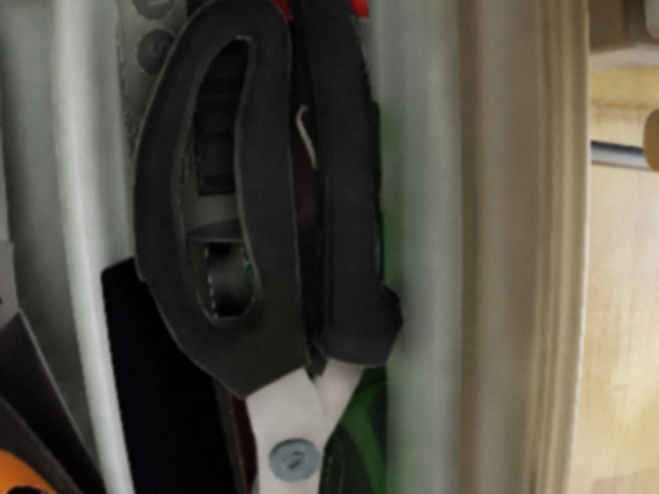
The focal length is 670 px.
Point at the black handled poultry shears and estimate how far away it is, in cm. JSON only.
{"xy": [323, 116], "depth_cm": 16.7}
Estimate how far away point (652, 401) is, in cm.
115.4
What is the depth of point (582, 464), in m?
1.161
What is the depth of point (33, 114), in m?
0.184
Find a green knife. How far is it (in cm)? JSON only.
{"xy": [357, 435], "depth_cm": 22.0}
